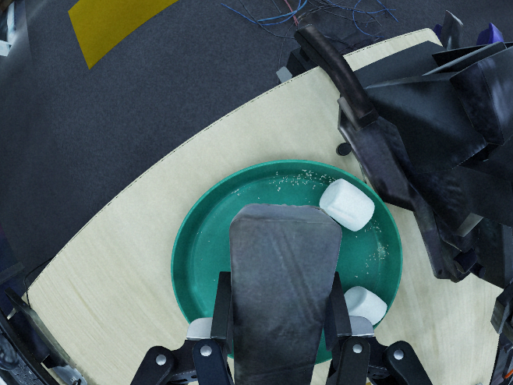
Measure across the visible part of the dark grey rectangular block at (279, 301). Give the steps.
Physical size: about 4.6 cm
Endpoints: (232, 301), (328, 301)
Size in pixels = 328 - 232 = 96 px
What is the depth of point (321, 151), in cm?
17.2
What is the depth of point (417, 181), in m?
0.155
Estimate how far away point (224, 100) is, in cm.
84.7
